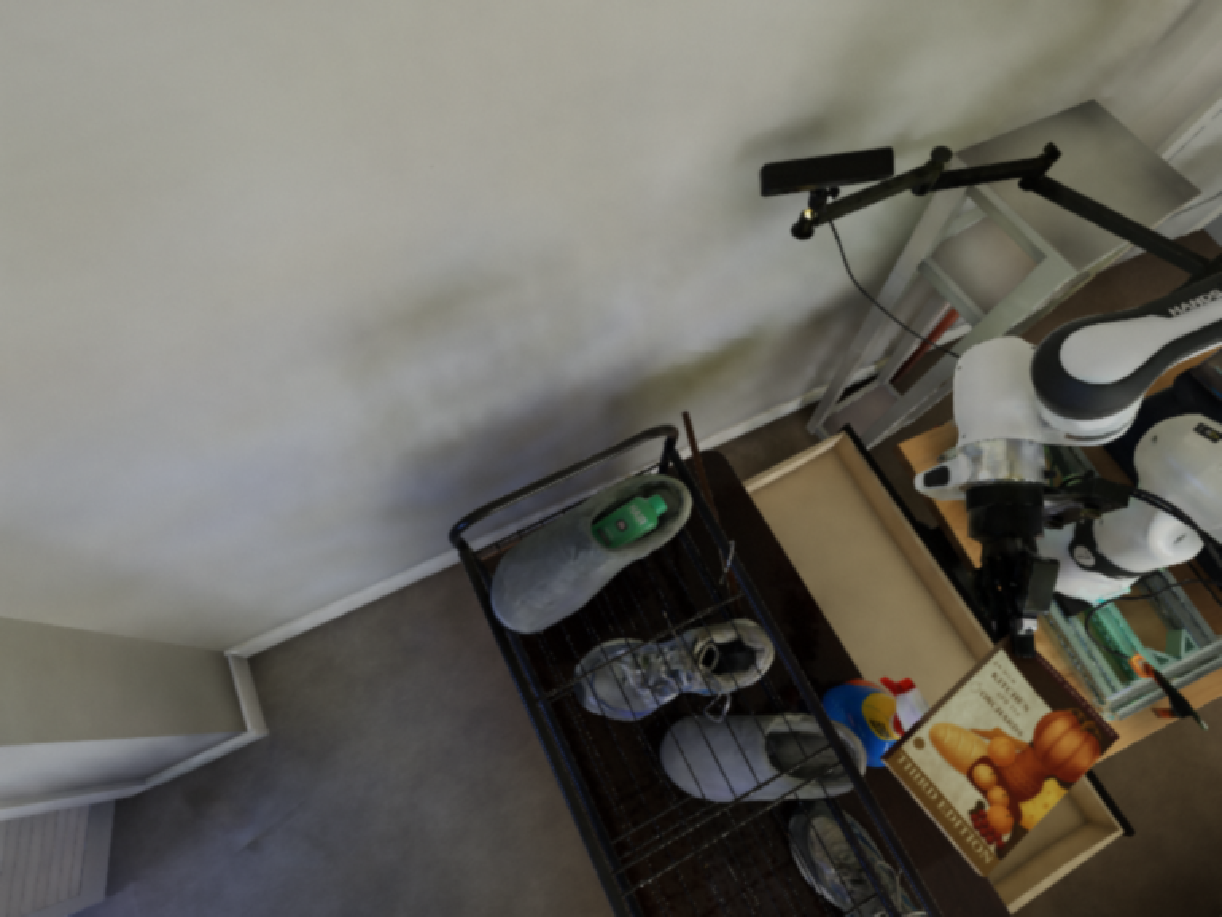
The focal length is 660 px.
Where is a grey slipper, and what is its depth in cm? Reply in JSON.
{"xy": [544, 556], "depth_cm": 72.9}
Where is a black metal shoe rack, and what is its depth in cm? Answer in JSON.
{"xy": [594, 854], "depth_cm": 68.8}
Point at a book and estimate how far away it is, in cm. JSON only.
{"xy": [990, 750], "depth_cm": 66.8}
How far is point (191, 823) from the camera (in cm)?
165.0
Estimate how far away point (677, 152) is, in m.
0.824
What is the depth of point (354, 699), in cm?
176.1
